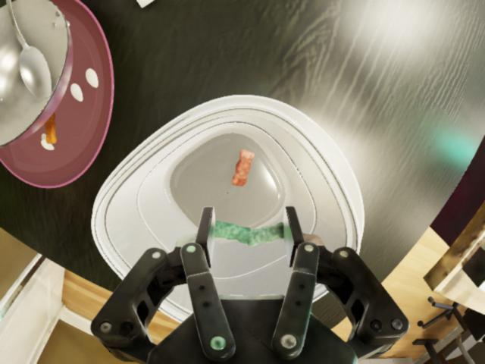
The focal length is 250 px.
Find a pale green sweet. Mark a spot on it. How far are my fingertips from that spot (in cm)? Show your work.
Where the fingertips would meet: pixel (248, 214), depth ≈ 17.5 cm
Pale green sweet: pixel (267, 237), depth ≈ 17.0 cm
Ahead = object depth − fingertip depth = 17.0 − 17.5 = -0.5 cm
Right of the fingertips ≈ 1.3 cm
Down from the fingertips ≈ 1.5 cm
Distance = √(ahead² + right² + down²) = √((-0.5)² + 1.3² + 1.5²) = 2.0 cm
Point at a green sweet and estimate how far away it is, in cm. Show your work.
Pixel: (222, 230)
Edges: (215, 228), (247, 235)
Size in pixels = √((247 − 215)² + (235 − 228)²) = 33 px
Actual size ≈ 2.3 cm
Depth = focal length × actual size / size in pixels = 250 × 2.3 / 33 = 17.4 cm
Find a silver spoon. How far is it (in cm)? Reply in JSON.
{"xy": [37, 67], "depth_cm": 15.5}
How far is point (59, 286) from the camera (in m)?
1.171
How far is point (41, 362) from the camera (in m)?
0.949
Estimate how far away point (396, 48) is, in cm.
17.3
